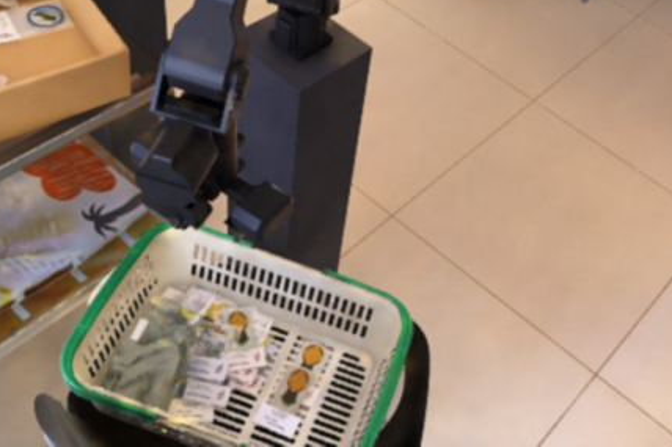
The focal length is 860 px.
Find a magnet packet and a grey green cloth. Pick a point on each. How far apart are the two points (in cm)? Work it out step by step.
Magnet packet: pixel (197, 386), depth ≈ 121.5 cm
Grey green cloth: pixel (156, 358), depth ≈ 118.7 cm
Offset across the image ≈ 6.7 cm
Depth offset = 121.5 - 118.7 = 2.8 cm
Straight-line distance = sqrt(offset across the image^2 + depth offset^2) = sqrt(6.7^2 + 2.8^2) = 7.3 cm
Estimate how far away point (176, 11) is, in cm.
240.9
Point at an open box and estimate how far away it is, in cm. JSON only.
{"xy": [55, 83], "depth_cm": 96.7}
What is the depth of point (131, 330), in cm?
124.6
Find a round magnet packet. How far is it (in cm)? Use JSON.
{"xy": [0, 30], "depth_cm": 108.9}
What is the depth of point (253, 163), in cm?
129.8
